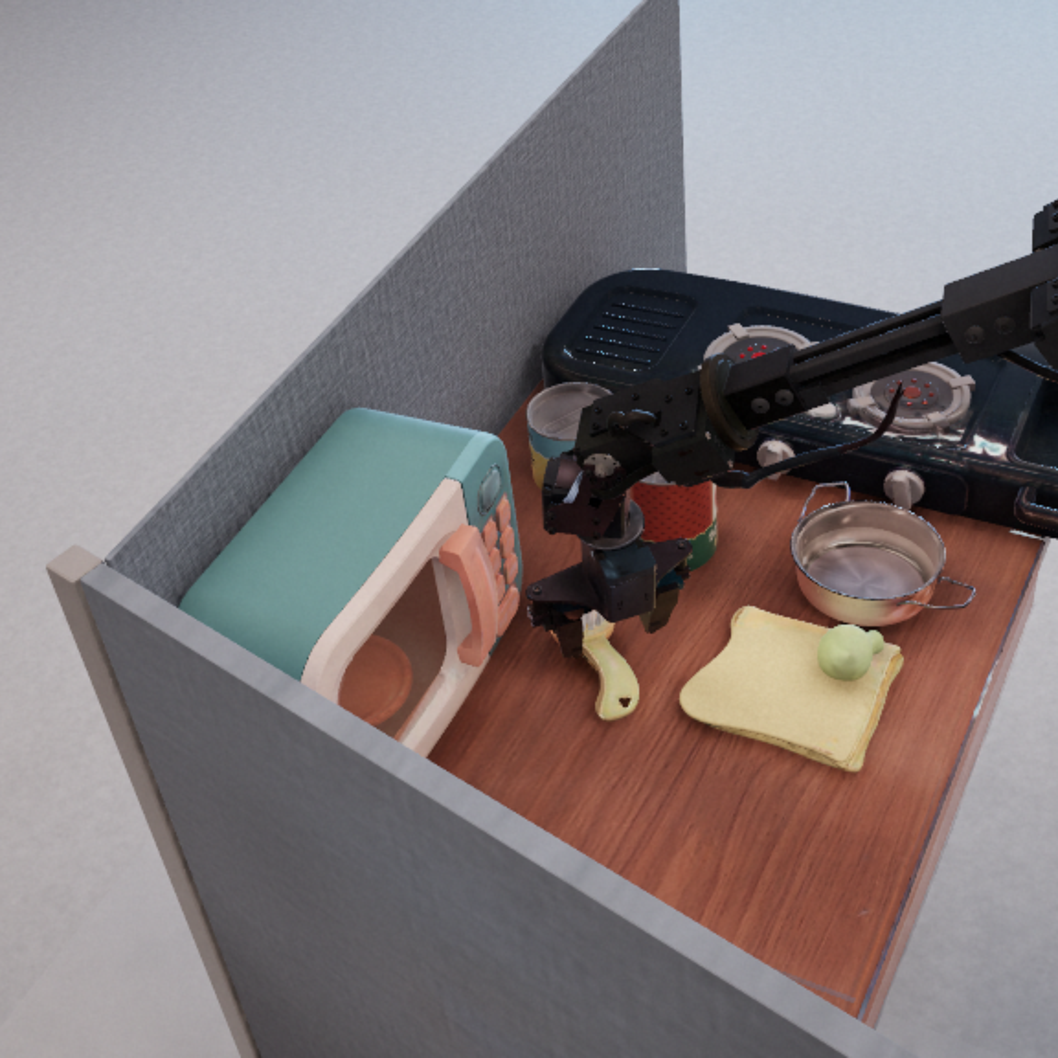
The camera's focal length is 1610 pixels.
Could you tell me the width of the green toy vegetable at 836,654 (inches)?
1.3 inches

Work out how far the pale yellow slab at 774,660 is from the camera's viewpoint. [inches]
39.2 inches

